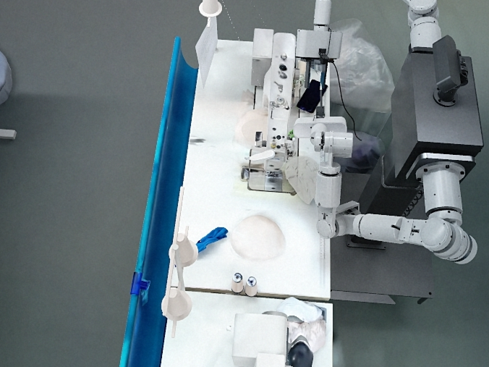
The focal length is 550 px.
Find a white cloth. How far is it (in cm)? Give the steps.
Position in the image: (289, 308)
Edge pixels: (280, 303), (321, 317)
Size in the image = √((321 − 280)² + (317 − 303)²) = 43 px
Actual size ≈ 13.9 cm
Depth = focal length × actual size ÷ size in the image = 550 × 13.9 ÷ 43 = 177.8 cm
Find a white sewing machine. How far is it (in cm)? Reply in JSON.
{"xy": [271, 72], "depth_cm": 201.6}
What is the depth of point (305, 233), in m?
1.95
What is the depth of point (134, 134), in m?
3.03
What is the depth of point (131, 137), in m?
3.02
